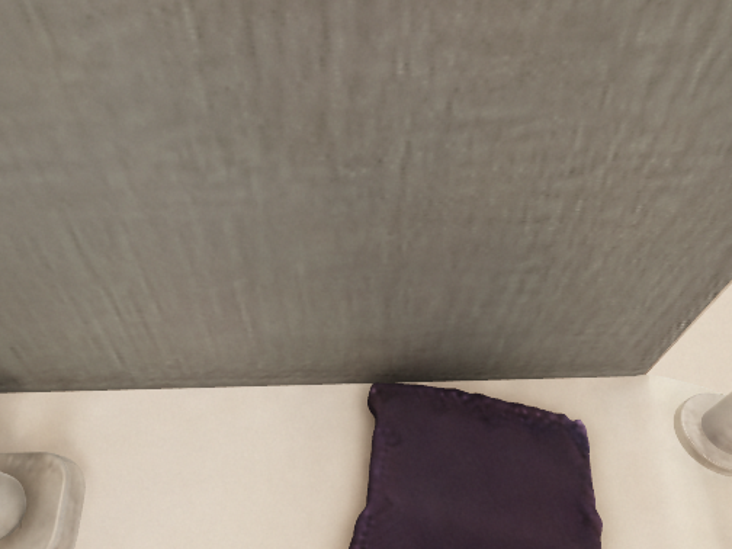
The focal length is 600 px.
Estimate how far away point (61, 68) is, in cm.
16.6
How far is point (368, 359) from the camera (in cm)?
29.6
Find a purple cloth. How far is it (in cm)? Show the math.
Position in the image: (498, 495)
Edge pixels: (361, 512), (601, 547)
Size in the image = √((601 − 361)² + (547 − 512)²) = 243 px
Actual size ≈ 10.1 cm
Distance = focal length × actual size / size in the image = 600 × 10.1 / 243 = 24.9 cm
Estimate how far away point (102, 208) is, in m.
0.209
